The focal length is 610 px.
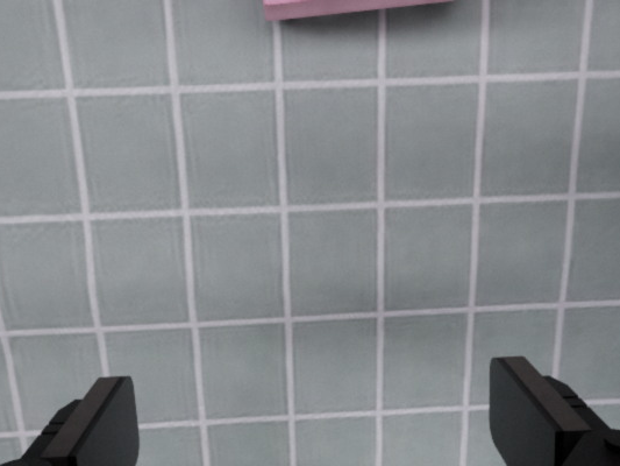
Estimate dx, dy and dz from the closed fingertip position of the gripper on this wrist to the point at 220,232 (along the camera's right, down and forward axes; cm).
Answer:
(-3.7, -4.0, 9.3)

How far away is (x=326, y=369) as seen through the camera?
0.872 feet

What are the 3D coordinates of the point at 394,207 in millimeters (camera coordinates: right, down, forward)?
(34, -10, 247)

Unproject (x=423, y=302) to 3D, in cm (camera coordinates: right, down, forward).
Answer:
(4.8, 2.9, 25.9)

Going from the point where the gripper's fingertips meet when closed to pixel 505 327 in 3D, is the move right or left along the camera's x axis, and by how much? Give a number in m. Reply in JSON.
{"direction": "right", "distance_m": 0.084}

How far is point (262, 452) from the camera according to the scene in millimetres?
276

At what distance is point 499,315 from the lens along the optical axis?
0.26m

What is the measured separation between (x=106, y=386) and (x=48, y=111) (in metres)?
0.13

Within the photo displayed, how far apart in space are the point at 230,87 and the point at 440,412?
0.17 meters

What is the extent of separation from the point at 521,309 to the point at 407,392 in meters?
0.06

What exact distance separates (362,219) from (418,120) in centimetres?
4.5

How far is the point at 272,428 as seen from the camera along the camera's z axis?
0.27 m

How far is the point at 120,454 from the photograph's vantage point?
13.3cm

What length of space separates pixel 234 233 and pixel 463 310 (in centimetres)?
10.3

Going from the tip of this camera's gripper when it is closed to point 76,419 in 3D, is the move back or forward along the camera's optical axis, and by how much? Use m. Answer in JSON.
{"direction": "back", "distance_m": 0.032}

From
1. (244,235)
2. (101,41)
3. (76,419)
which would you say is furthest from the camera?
(244,235)

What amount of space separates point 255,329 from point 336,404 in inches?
2.04

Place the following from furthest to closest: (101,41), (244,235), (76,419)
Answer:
(244,235) → (101,41) → (76,419)

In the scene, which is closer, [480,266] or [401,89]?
[401,89]

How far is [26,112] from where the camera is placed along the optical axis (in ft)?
0.75

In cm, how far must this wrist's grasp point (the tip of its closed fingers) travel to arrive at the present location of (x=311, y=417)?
12.6

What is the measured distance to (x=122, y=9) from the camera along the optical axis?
0.725 ft

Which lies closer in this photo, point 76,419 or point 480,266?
point 76,419

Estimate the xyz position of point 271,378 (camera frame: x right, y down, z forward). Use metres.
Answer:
(-0.017, 0.063, 0.265)

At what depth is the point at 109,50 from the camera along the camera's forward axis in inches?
8.85

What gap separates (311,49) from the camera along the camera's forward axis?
0.23 metres

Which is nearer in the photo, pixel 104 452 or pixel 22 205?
pixel 104 452
